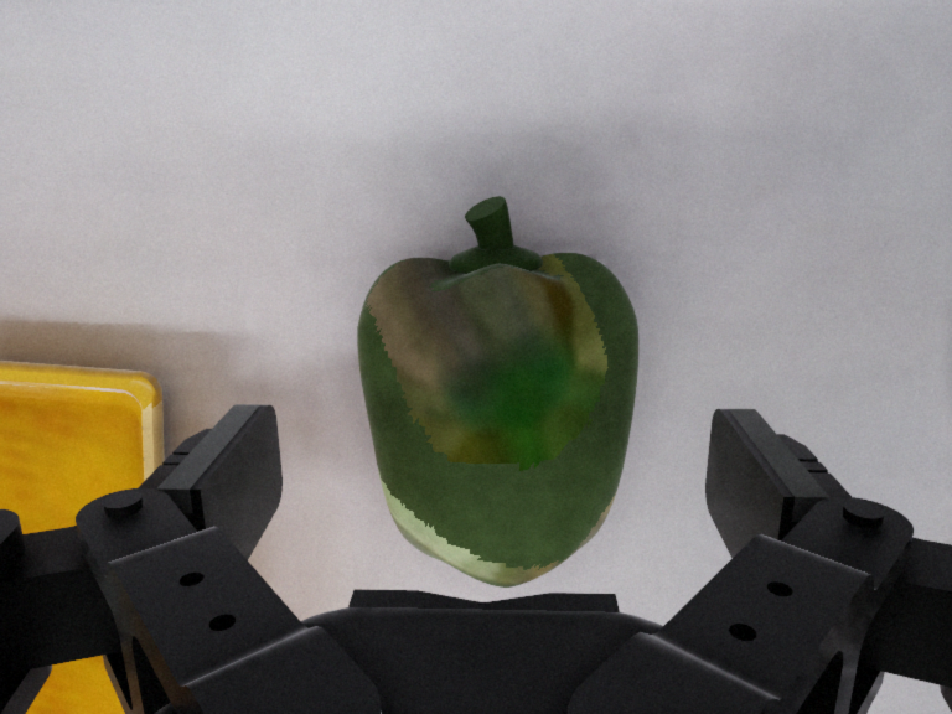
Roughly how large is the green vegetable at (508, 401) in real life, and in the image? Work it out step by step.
True size: about 8.3 cm
Opposite edges: (471, 208), (542, 575)
Apparent size = sqrt((542 - 471)^2 + (575 - 208)^2) = 374 px
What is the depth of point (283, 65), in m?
0.182
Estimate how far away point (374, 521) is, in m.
0.219
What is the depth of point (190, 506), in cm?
11.1
